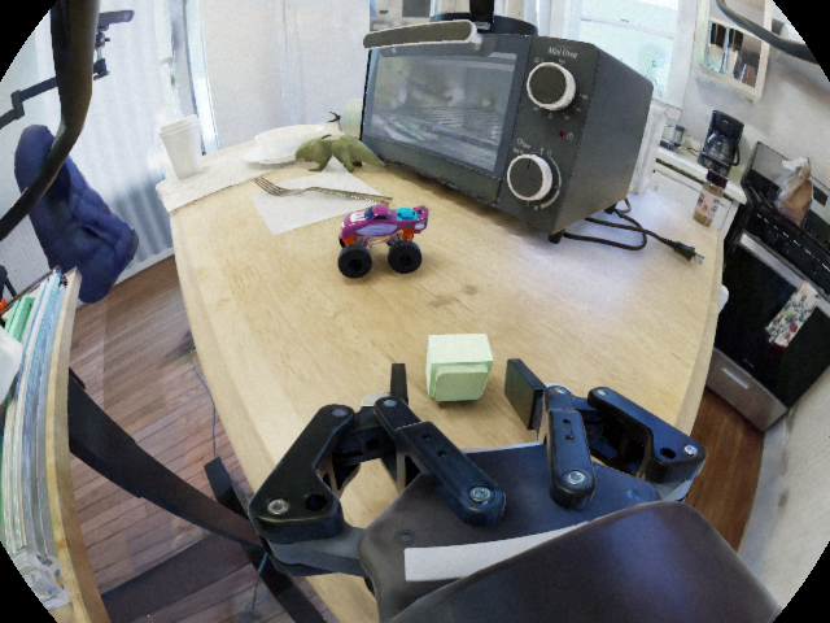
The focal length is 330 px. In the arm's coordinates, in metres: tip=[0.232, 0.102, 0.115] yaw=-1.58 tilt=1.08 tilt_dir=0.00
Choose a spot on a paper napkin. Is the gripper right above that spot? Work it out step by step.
Paper napkin: pixel (315, 205)
Spot straight below the gripper: (451, 395)
Gap right in the image ≈ -0.124 m
Gap up in the image ≈ 0.260 m
Image right, in the arm's axes = (cos(yaw), sin(yaw)) = (cos(-1.58), sin(-1.58)) = (-0.009, -1.000)
Image up, in the arm's axes = (-sin(yaw), cos(yaw)) = (1.000, -0.009)
Move = gap right × image right + gap up × image up = -0.124 × (-0.009, -1.000) + 0.260 × (1.000, -0.009) = (0.261, 0.122) m
New position = tip + move = (0.232, 0.102) + (0.261, 0.122) = (0.493, 0.224) m
Distance to move = √(0.261² + 0.122²) = 0.288 m
Lined up (within 0.02 m)? 0.288 ≥ 0.02, so no
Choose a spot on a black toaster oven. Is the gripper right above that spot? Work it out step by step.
Black toaster oven: pixel (503, 95)
Spot straight below the gripper: (451, 395)
Gap right in the image ≈ 0.076 m
Gap up in the image ≈ 0.231 m
Image right, in the arm's axes = (cos(yaw), sin(yaw)) = (cos(-1.58), sin(-1.58)) = (-0.009, -1.000)
Image up, in the arm's axes = (-sin(yaw), cos(yaw)) = (1.000, -0.009)
Move = gap right × image right + gap up × image up = 0.076 × (-0.009, -1.000) + 0.231 × (1.000, -0.009) = (0.230, -0.078) m
New position = tip + move = (0.232, 0.102) + (0.230, -0.078) = (0.462, 0.024) m
Distance to move = √(0.230² + (-0.078)²) = 0.243 m
Lined up (within 0.02 m)? 0.243 ≥ 0.02, so no
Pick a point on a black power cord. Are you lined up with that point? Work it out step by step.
Black power cord: pixel (686, 252)
Spot straight below the gripper: (451, 395)
Gap right in the image ≈ 0.327 m
Gap up in the image ≈ 0.153 m
Image right, in the arm's axes = (cos(yaw), sin(yaw)) = (cos(-1.58), sin(-1.58)) = (-0.009, -1.000)
Image up, in the arm's axes = (-sin(yaw), cos(yaw)) = (1.000, -0.009)
Move = gap right × image right + gap up × image up = 0.327 × (-0.009, -1.000) + 0.153 × (1.000, -0.009) = (0.150, -0.328) m
New position = tip + move = (0.232, 0.102) + (0.150, -0.328) = (0.382, -0.226) m
Distance to move = √(0.150² + (-0.328)²) = 0.361 m
Lined up (within 0.02 m)? 0.361 ≥ 0.02, so no
